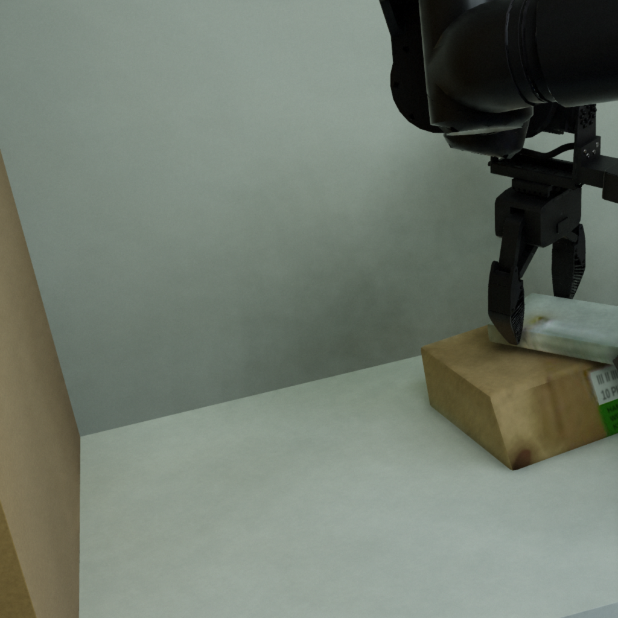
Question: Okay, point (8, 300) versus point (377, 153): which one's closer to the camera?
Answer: Point (8, 300)

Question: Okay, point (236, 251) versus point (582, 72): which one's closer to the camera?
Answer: Point (582, 72)

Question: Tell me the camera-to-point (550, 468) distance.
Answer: 1.27 m

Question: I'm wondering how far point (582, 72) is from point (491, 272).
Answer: 0.49 m

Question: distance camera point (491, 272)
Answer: 1.31 m

